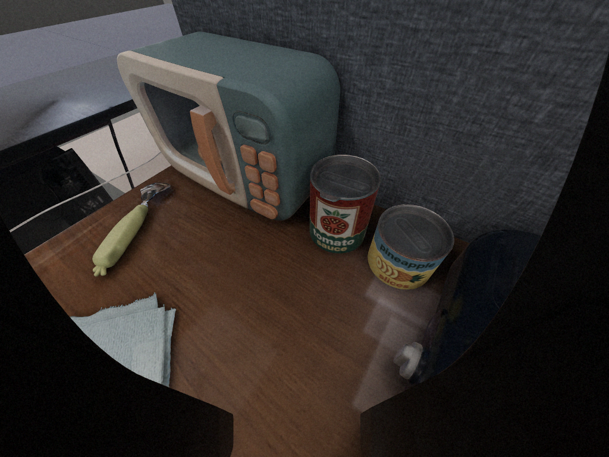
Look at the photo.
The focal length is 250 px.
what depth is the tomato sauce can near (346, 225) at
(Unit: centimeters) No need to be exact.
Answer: Roughly 24 cm from the viewpoint.
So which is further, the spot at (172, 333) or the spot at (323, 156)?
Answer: The spot at (323, 156) is farther.
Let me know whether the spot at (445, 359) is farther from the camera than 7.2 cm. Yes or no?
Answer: Yes.
